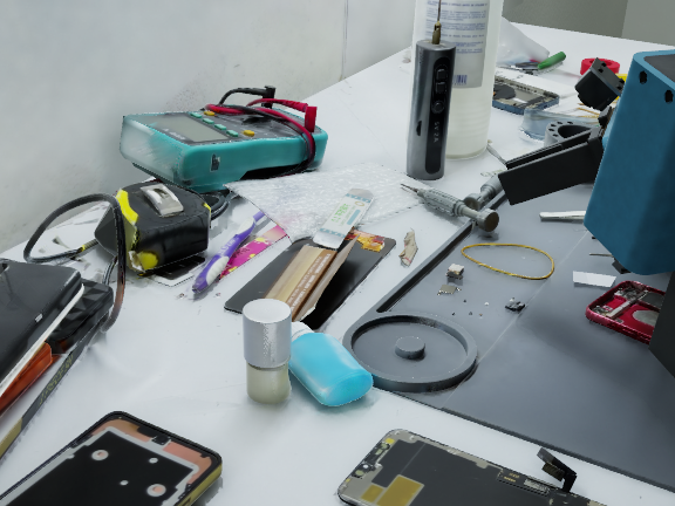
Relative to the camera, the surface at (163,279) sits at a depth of 27 in.
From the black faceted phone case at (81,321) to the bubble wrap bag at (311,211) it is 9 in.
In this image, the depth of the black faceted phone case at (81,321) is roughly 23 in.
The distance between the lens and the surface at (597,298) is 27 in.
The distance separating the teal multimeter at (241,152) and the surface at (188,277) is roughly 6 in.
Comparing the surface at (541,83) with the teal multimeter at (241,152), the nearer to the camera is the teal multimeter at (241,152).
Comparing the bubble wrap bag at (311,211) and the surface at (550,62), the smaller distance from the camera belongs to the bubble wrap bag at (311,211).
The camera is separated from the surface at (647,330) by 25 in.
